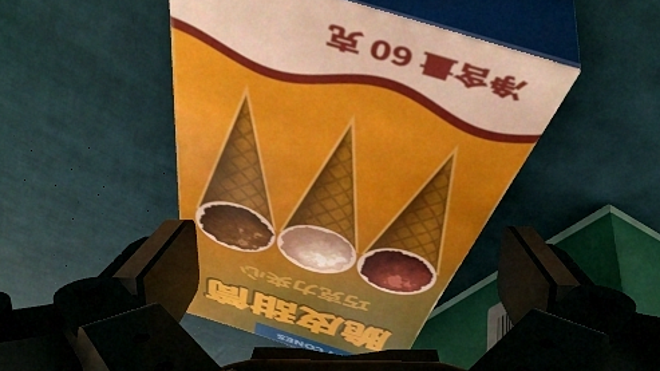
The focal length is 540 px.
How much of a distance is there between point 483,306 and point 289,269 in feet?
0.25

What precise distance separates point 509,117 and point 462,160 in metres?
0.02

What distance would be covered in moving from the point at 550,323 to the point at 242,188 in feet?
0.30

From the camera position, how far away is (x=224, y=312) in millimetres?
208

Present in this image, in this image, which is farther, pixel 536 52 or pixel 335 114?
pixel 335 114

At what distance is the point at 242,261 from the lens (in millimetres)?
179

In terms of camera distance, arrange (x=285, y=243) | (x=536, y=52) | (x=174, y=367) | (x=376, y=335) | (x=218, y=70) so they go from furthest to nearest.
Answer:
(x=376, y=335), (x=285, y=243), (x=218, y=70), (x=536, y=52), (x=174, y=367)

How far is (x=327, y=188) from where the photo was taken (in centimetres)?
14.4

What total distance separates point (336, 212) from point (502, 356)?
7.9 centimetres

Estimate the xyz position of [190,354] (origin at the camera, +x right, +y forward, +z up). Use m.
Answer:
(-0.020, 0.078, -0.024)

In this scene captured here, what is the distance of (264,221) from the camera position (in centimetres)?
16.1

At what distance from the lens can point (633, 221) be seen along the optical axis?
0.540ft

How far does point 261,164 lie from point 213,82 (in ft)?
0.09

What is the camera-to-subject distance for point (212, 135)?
0.14 metres

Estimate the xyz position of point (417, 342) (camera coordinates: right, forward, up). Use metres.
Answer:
(0.037, 0.228, -0.067)

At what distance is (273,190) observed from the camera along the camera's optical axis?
0.15 m

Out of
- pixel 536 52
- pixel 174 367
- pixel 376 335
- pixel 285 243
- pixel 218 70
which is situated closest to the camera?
pixel 174 367

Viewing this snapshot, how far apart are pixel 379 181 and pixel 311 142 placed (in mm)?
20

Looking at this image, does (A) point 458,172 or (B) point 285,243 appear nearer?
(A) point 458,172

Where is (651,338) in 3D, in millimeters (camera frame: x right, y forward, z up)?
(61, 98, -29)

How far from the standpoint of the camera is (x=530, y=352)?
0.08 m

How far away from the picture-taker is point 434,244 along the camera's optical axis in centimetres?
15.0
